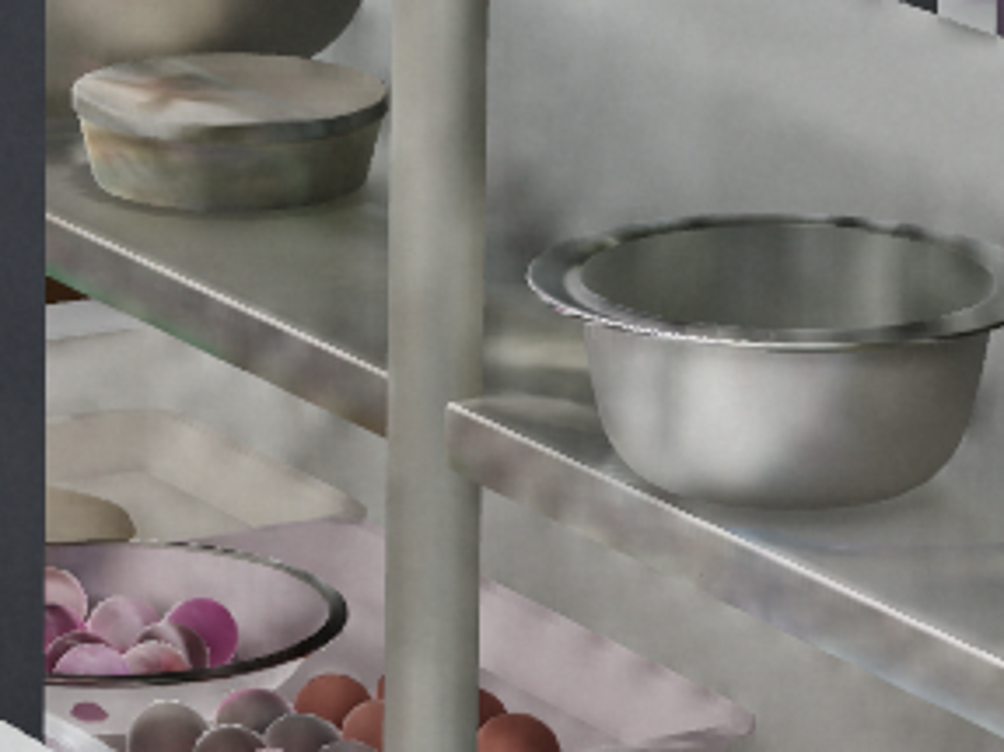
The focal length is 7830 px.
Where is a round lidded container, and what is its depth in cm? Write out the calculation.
Location: (201, 110)
Opposite edges: (74, 97), (388, 97)
Size in pixels = 388 − 74 = 314 px
Real size ≈ 14.7 cm
Distance = focal length × real size / size in pixels = 7830 × 14.7 / 314 = 366.6 cm
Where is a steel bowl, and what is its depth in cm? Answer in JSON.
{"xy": [704, 355], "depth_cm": 313.9}
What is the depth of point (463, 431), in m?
3.31
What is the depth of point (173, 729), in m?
3.61
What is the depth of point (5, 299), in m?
3.07
